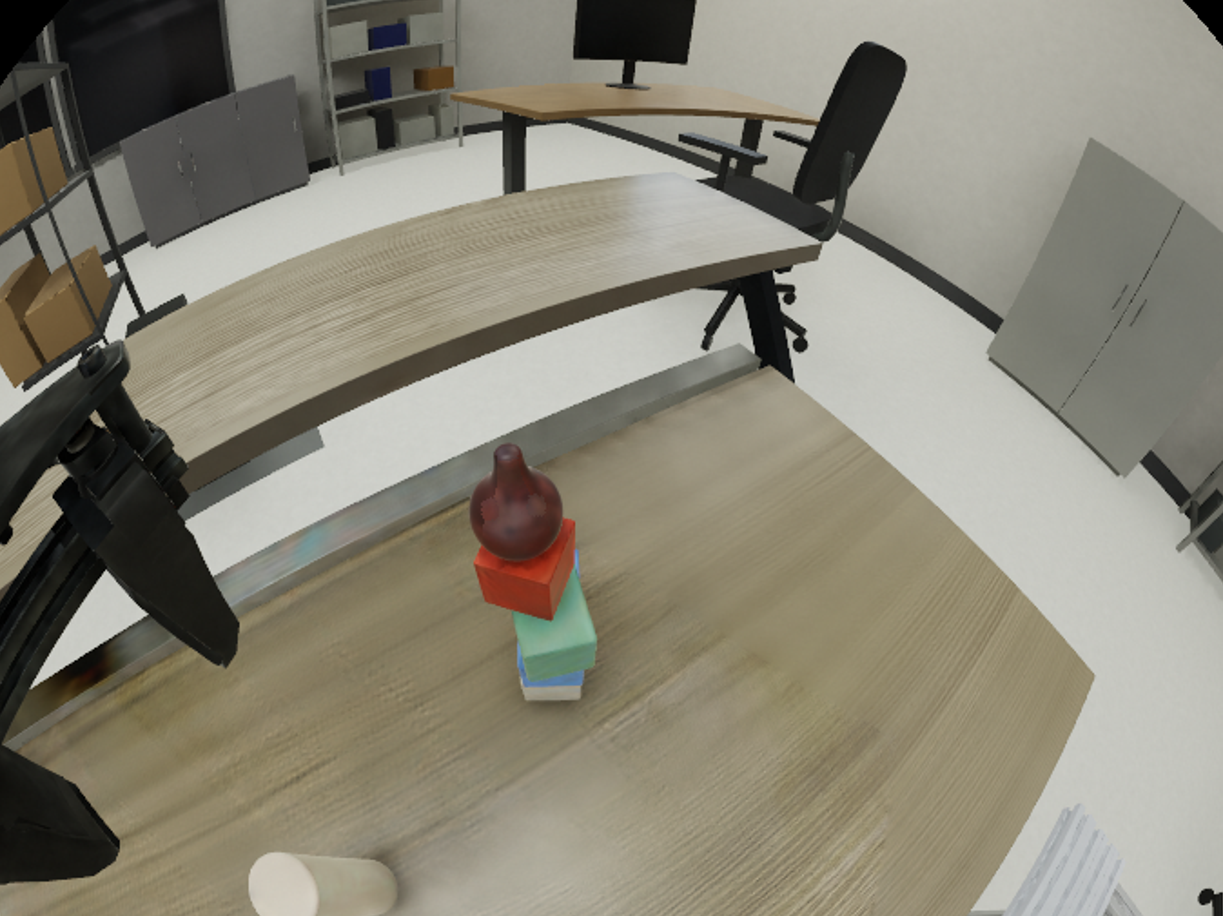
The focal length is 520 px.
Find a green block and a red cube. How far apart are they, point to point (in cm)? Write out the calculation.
Green block: at (563, 646), depth ≈ 18.8 cm
Red cube: at (508, 577), depth ≈ 17.3 cm
Offset in the image plane ≈ 3.2 cm
Depth offset = 18.8 - 17.3 = 1.5 cm
Total distance = √(offset in the image plane² + depth offset²) = √(3.2² + 1.5²) = 3.5 cm
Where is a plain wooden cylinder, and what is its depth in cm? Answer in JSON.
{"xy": [280, 877], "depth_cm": 11.8}
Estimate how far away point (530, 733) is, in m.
0.247
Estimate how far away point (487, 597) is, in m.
0.191
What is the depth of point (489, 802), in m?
0.223
